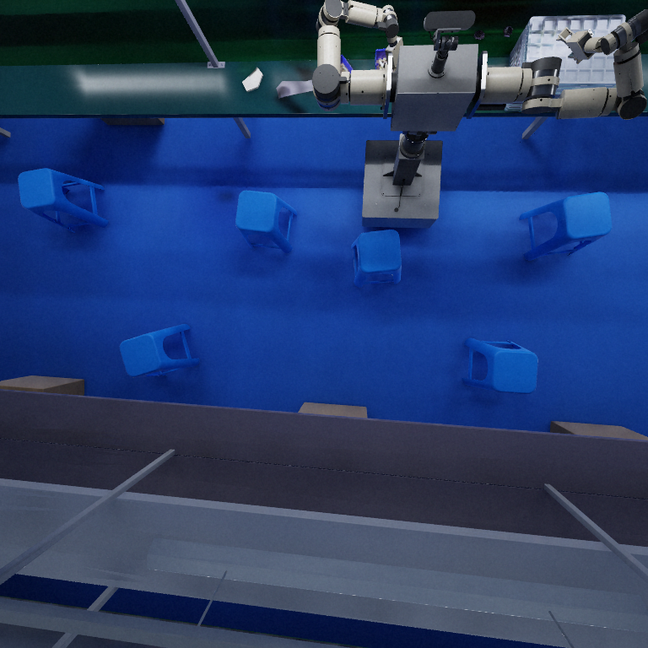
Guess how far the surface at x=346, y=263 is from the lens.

The camera is 9ft from the surface at x=346, y=263.

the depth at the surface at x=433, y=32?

6ft, roughly.

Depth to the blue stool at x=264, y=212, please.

Roughly 7ft.

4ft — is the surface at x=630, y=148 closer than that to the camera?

no

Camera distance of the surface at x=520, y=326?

Close to 8ft.

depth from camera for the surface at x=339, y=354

Around 9ft.

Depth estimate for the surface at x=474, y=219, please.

About 8ft from the camera.

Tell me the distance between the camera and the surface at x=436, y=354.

Maybe 8ft.

